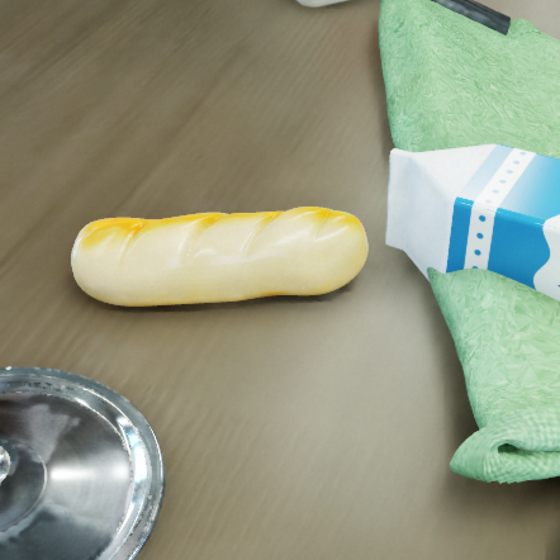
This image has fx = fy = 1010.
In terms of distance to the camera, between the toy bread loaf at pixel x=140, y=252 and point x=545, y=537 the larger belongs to the toy bread loaf at pixel x=140, y=252.
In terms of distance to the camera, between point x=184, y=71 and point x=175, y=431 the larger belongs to point x=184, y=71.
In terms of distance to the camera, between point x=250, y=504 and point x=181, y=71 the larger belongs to point x=181, y=71.
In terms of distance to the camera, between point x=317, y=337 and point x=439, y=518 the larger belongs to point x=317, y=337.
